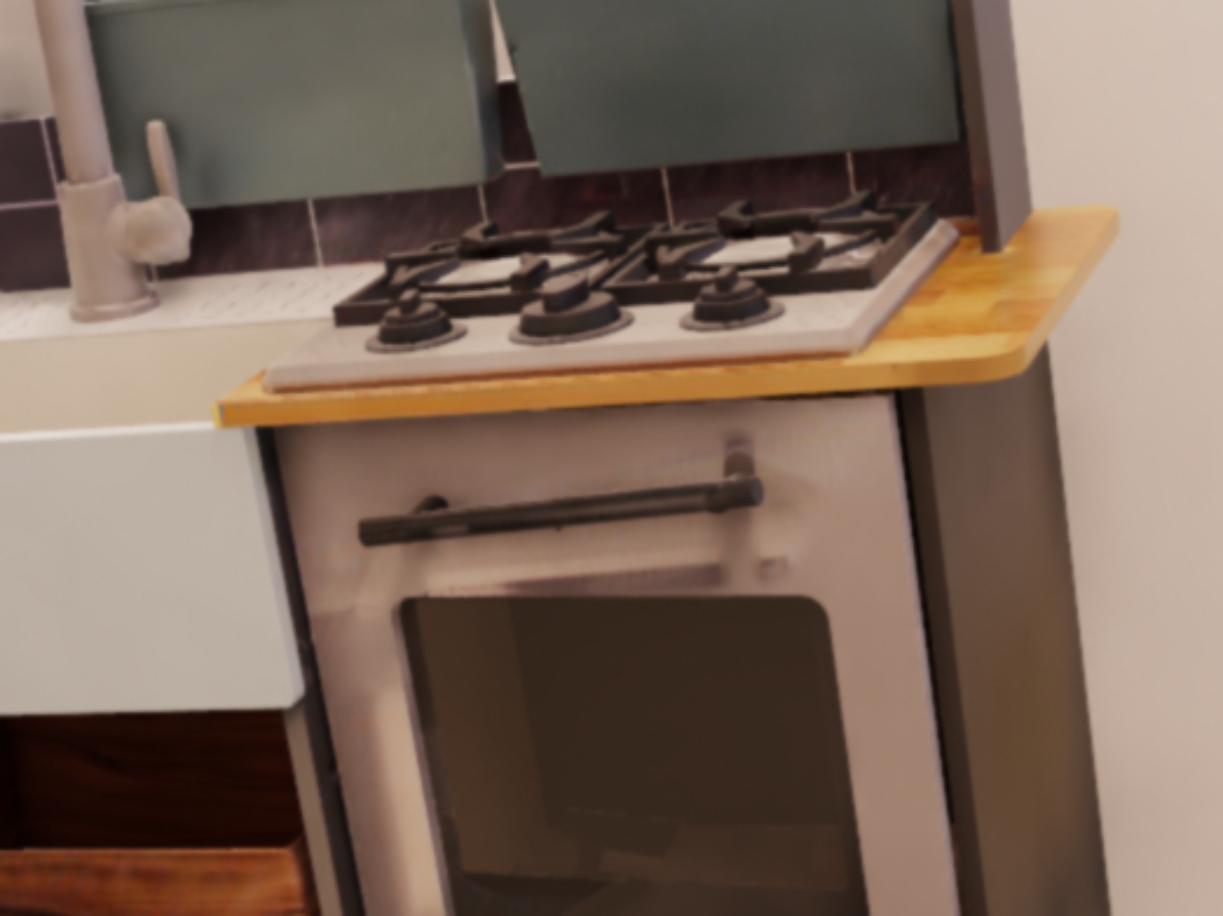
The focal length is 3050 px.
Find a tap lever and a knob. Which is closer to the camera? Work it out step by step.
Tap lever: pixel (165, 237), depth: about 163.6 cm
Knob: pixel (561, 317), depth: about 140.0 cm
Comparison: 140.0 < 163.6
Closer: knob
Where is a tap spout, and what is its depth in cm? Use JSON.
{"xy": [73, 78], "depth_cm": 162.8}
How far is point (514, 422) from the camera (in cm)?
141.5
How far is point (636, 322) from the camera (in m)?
1.416
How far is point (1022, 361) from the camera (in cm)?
132.2
